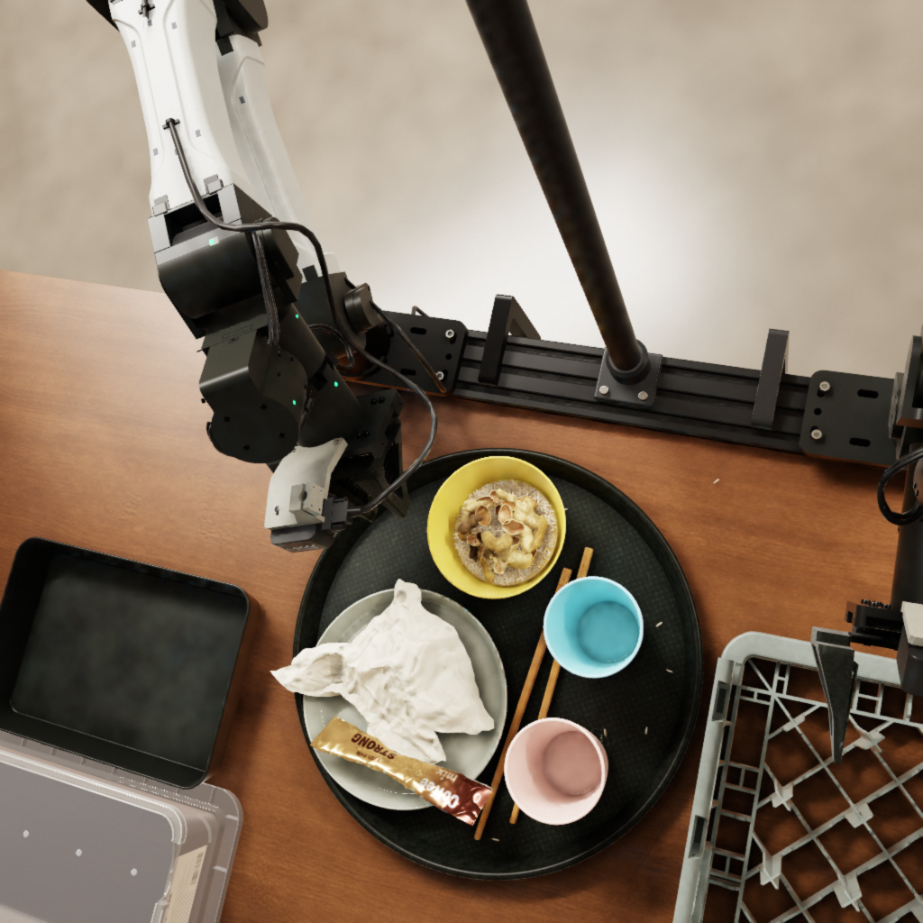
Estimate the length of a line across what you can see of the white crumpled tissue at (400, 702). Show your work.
Physical span ≈ 12.9 cm
Edge pixels: (354, 638), (442, 760)
Span in pixels = √((442 − 354)² + (760 − 638)²) = 150 px
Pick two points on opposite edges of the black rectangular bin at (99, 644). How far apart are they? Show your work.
Physical span ≈ 18.5 cm
Edge pixels: (91, 759), (142, 562)
Span in pixels = √((142 − 91)² + (759 − 562)²) = 203 px
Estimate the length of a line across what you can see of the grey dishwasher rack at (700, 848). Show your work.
Physical span ≈ 20.6 cm
Edge pixels: (797, 639), (797, 914)
Span in pixels = 914 − 639 = 275 px
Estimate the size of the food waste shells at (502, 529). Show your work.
Physical span ≈ 6.8 cm
Edge pixels: (488, 495), (519, 568)
Span in pixels = √((519 − 488)² + (568 − 495)²) = 79 px
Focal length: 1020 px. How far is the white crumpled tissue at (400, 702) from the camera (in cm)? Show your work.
Depth = focal length × physical span / span in pixels = 1020 × 12.9 / 150 = 87.7 cm
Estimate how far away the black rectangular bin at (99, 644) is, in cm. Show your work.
Depth = focal length × physical span / span in pixels = 1020 × 18.5 / 203 = 93.0 cm
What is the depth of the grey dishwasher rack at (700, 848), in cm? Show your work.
Depth = focal length × physical span / span in pixels = 1020 × 20.6 / 275 = 76.4 cm
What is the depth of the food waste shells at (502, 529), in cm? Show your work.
Depth = focal length × physical span / span in pixels = 1020 × 6.8 / 79 = 87.8 cm
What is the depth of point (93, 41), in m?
2.15
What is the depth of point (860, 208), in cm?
161.3
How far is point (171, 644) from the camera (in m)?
0.97
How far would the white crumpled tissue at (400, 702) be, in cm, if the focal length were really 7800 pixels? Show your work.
Depth = focal length × physical span / span in pixels = 7800 × 12.9 / 150 = 670.8 cm
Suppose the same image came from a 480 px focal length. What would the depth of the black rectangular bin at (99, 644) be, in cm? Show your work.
Depth = focal length × physical span / span in pixels = 480 × 18.5 / 203 = 43.7 cm
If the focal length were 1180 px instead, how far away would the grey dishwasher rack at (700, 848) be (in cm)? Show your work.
Depth = focal length × physical span / span in pixels = 1180 × 20.6 / 275 = 88.4 cm
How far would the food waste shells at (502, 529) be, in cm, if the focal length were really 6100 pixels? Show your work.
Depth = focal length × physical span / span in pixels = 6100 × 6.8 / 79 = 525.1 cm
